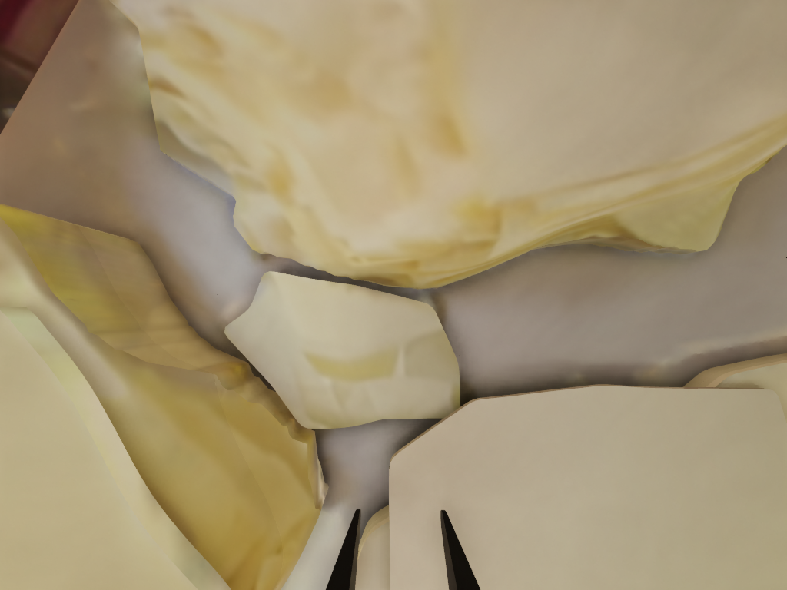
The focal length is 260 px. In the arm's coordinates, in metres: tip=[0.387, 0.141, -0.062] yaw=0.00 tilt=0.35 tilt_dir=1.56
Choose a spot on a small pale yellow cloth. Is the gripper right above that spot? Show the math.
Small pale yellow cloth: at (313, 339)
Where the gripper would land: (400, 499)
Offset right in the picture ≈ -0.037 m
Offset up in the picture ≈ 0.065 m
Picture right, in the arm's axes = (cos(yaw), sin(yaw)) = (cos(0.00), sin(0.00)) = (1.000, 0.000)
Picture up, in the arm's axes = (-sin(yaw), cos(yaw)) = (0.000, 1.000)
Move = offset right × picture right + offset up × picture up = -0.037 × (1.000, 0.000) + 0.065 × (0.000, 1.000) = (-0.037, 0.065) m
Goal = tip + move = (0.387, 0.141) + (-0.037, 0.065) = (0.350, 0.206) m
Distance to move = √((-0.037)² + 0.065²) = 0.075 m
Lined up (within 0.02 m)? 0.075 ≥ 0.02, so no
